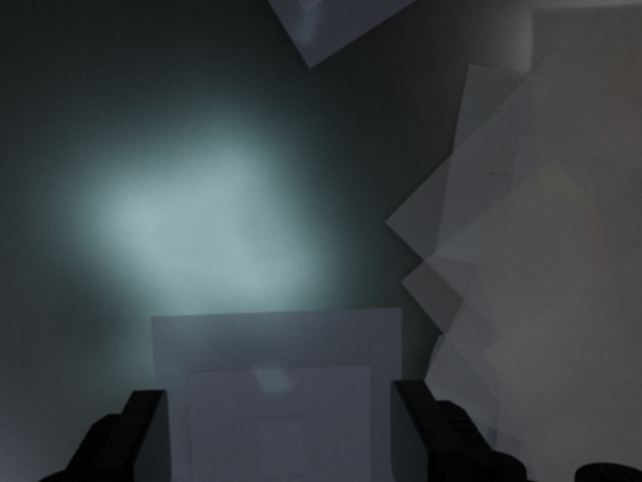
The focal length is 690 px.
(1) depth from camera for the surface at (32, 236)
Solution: ~0.186 m.
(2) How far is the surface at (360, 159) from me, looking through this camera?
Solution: ~0.192 m.
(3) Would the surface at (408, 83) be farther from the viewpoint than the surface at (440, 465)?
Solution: Yes.
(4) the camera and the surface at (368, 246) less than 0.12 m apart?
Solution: No.
